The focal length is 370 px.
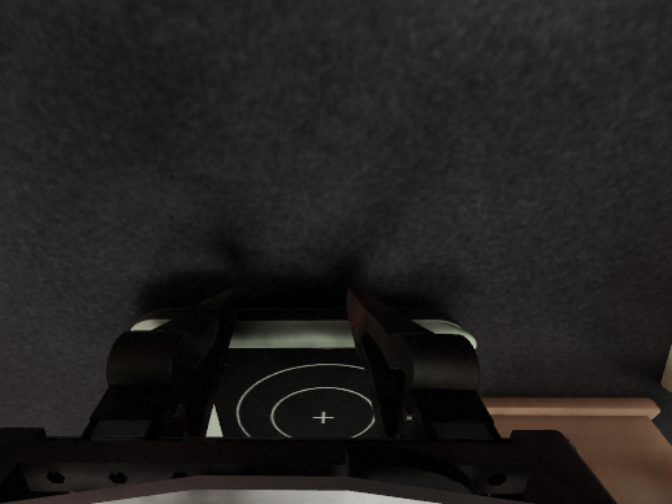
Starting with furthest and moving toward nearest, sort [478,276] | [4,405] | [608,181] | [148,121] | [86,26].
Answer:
[4,405] > [478,276] > [608,181] > [148,121] > [86,26]

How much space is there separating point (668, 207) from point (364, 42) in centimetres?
16.0

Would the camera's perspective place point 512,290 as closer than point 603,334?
Yes

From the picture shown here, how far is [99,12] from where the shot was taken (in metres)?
0.114

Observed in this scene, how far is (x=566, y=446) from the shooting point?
0.323ft

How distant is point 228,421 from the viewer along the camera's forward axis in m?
0.210

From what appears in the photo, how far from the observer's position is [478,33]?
0.134m

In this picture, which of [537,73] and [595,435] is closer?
[537,73]

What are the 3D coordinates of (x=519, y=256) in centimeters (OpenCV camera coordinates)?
(8.9, 0.2, 19.8)

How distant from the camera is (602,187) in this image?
0.178 meters

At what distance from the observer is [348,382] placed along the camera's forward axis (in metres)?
0.195

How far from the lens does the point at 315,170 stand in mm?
157

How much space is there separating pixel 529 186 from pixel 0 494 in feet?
0.668

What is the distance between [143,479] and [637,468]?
0.980 ft

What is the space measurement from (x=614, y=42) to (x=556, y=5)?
0.026 metres

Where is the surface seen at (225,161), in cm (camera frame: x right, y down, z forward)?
(-4.8, -3.8, 15.0)

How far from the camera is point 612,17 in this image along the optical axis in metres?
0.136

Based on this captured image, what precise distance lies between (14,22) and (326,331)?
0.166m

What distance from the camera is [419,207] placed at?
17.4cm

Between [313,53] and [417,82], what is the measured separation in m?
0.040

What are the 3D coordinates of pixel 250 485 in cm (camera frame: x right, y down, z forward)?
(-1.6, 4.3, 6.6)

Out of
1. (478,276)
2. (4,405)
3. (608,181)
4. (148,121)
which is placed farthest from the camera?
(4,405)

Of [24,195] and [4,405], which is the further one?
[4,405]
